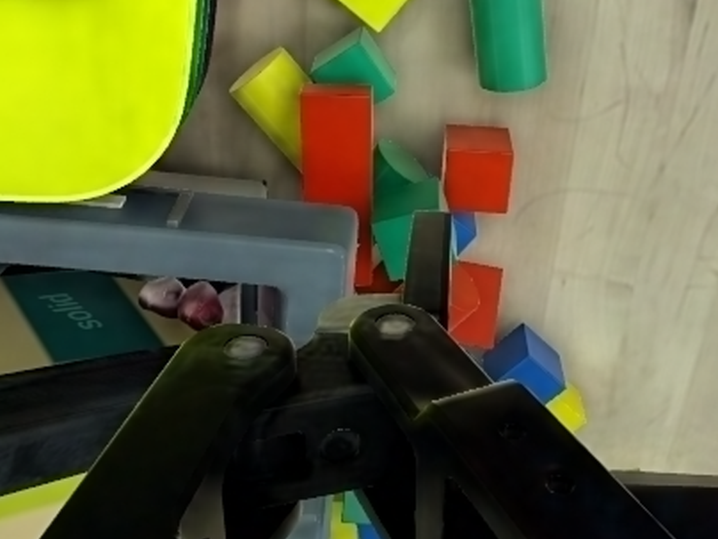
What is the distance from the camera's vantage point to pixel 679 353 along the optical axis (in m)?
0.469

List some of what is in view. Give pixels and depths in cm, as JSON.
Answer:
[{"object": "red cube block", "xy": [462, 182], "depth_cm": 39.4}]

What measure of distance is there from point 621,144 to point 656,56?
0.044 metres

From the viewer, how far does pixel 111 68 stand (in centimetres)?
33.6

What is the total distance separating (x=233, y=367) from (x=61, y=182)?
218mm

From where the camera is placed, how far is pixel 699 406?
1.594 feet

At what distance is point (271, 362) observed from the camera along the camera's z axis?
11.3 cm

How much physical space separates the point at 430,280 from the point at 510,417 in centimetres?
4.2

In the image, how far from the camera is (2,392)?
1.002 feet

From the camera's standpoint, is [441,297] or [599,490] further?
[441,297]

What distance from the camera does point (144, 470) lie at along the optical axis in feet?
0.315

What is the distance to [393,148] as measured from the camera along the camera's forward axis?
41.1 centimetres

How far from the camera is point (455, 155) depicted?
1.273ft

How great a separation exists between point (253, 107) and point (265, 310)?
0.095 meters

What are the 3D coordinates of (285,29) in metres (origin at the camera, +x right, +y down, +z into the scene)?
(-0.032, -0.104, 0.396)

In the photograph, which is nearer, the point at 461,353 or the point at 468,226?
the point at 461,353

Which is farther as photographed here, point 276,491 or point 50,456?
point 50,456

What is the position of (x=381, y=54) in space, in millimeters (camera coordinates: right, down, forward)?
(10, -94, 393)
